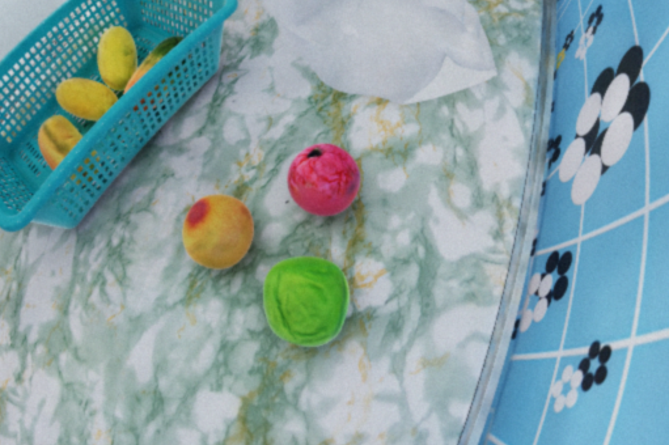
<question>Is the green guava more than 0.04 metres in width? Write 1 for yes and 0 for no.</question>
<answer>1</answer>
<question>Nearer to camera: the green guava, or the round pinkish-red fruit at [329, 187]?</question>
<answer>The green guava</answer>
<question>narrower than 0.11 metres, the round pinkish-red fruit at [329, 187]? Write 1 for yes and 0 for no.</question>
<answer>1</answer>
